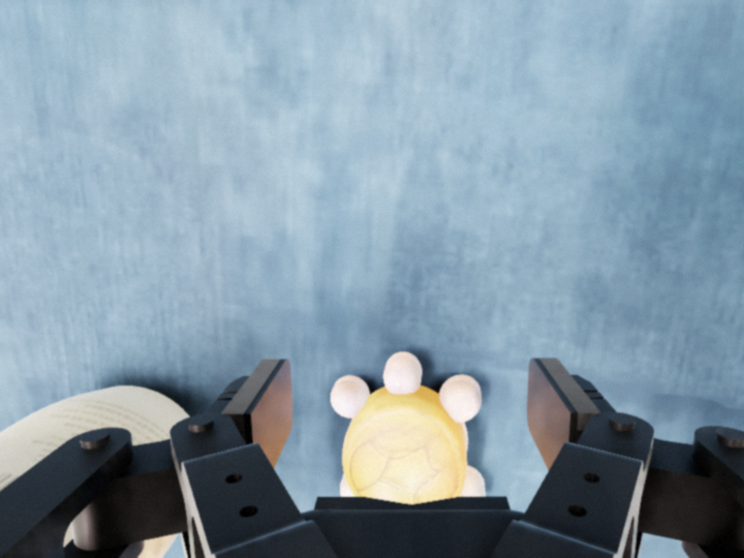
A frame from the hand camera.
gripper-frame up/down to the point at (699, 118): 0.078 meters up.
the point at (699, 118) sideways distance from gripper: 0.094 meters to the right.
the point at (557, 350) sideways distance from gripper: 0.055 meters to the right.
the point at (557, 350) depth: 0.195 meters.
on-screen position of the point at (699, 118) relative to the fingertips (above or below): Above.
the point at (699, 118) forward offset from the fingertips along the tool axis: 0.037 meters.
